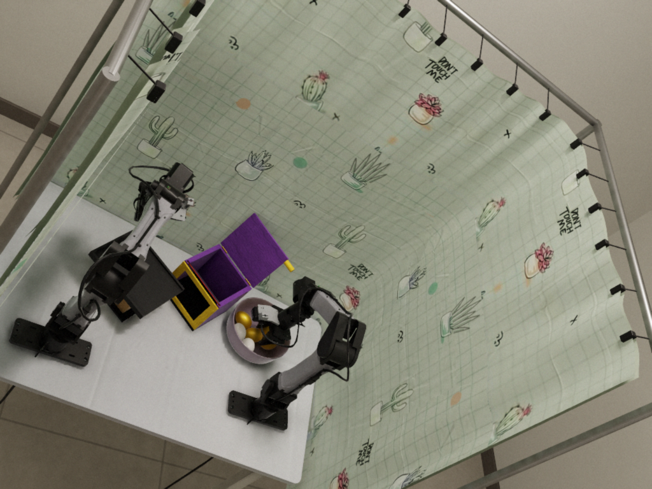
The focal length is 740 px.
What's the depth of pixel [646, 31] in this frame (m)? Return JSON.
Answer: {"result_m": 2.85}
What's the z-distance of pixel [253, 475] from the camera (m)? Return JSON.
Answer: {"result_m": 2.20}
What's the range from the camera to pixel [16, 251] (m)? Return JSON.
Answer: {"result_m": 1.95}
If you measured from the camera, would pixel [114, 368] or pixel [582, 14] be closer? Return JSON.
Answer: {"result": "pixel [114, 368]"}
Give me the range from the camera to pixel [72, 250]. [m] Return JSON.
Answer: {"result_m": 2.06}
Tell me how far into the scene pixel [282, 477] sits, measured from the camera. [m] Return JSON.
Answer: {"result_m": 2.10}
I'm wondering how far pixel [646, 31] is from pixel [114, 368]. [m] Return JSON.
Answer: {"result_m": 2.31}
